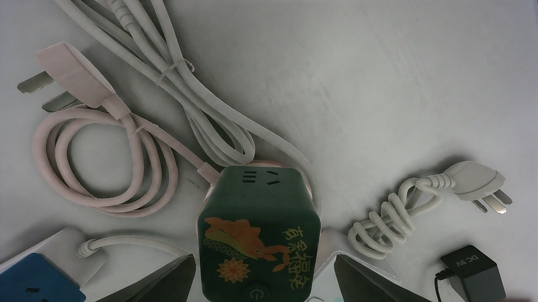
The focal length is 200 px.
* **finger alignment to the black plug near [467, 272]:** Right: 19.2 centimeters / down: 9.1 centimeters.
* **Up/down (gripper camera) from the gripper axis to the point at [353, 30]:** Up.
* **the point at [76, 98] above/below tool axis (wrist cam):** Up: 7.2 centimeters.
* **end effector lateral offset to the white socket near [75, 244]:** Left: 17.5 centimeters.
* **fingertips to the point at [255, 169]:** Left: 0.8 centimeters / up: 2.9 centimeters / forward: 3.8 centimeters.
* **the point at [76, 98] left or right of hand:** Left.
* **the point at [353, 30] sideways distance from gripper:** Right: 6.3 centimeters.
